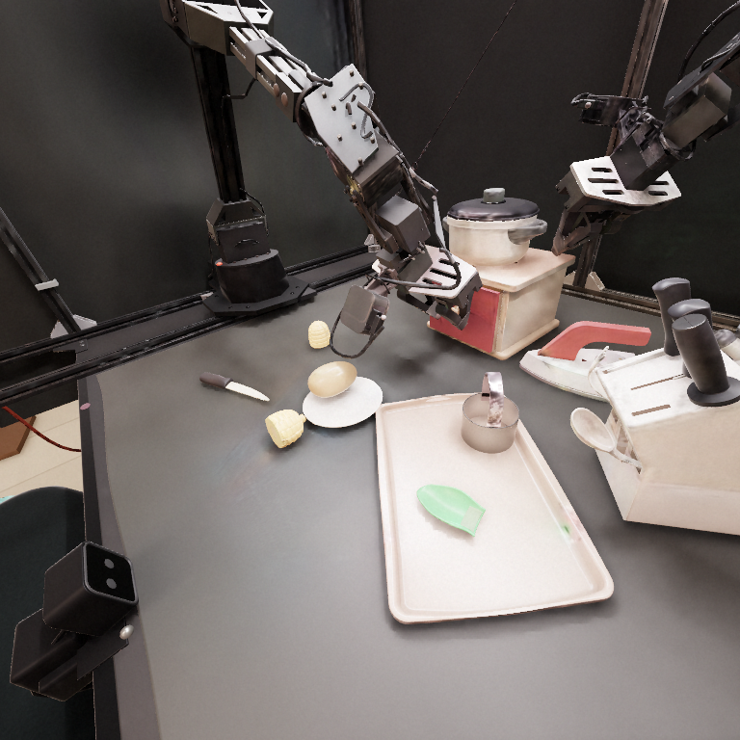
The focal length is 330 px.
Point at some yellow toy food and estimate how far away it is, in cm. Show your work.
Position in the image: (291, 427)
Edges: (270, 435), (304, 415)
Size in pixels = sqrt((304 - 270)^2 + (435 - 415)^2) = 39 px
Real size: about 4.1 cm
Depth = focal length * real size / size in pixels = 330 * 4.1 / 39 = 34.7 cm
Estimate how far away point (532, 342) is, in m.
0.48
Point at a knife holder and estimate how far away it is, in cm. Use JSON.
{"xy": [707, 489], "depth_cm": 22.3}
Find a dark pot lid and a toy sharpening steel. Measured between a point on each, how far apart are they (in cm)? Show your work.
Dark pot lid: at (519, 209), depth: about 40.5 cm
Toy sharpening steel: at (702, 393), depth: about 19.1 cm
Gap across the image: about 21.4 cm
Depth gap = 40.5 - 19.1 = 21.4 cm
Total distance = sqrt(gap across the image^2 + depth gap^2) = sqrt(21.4^2 + 21.4^2) = 30.3 cm
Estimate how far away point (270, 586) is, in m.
0.24
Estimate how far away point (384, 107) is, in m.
0.77
